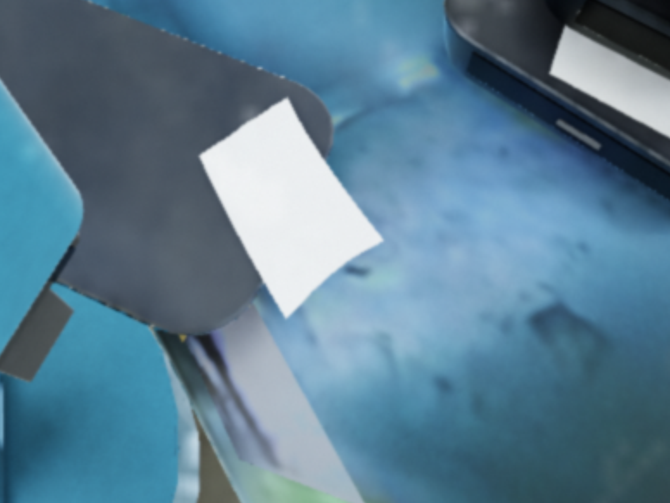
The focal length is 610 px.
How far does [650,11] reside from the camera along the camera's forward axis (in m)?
0.230

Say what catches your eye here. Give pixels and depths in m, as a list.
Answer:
- white paper slip (650,108): 0.248 m

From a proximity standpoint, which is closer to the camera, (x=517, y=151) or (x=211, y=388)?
(x=211, y=388)

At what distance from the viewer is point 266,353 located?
8.76 inches

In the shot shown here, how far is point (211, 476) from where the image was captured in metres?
0.917

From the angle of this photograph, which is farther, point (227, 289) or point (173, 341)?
point (173, 341)

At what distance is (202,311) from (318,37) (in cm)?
15.4

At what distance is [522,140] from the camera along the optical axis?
272mm

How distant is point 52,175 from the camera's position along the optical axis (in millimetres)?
87

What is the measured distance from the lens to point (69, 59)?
0.758ft

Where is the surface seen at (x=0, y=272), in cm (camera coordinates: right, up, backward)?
(-4.7, -0.3, -8.3)

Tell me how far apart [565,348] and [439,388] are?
52 mm

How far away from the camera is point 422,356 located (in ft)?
0.749

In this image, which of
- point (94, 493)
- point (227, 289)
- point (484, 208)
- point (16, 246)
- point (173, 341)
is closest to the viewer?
point (16, 246)

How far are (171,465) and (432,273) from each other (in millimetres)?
521

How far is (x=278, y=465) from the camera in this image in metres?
0.208

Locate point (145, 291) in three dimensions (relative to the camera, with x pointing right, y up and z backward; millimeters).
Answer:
(-62, -13, -197)

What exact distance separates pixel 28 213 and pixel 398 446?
164mm
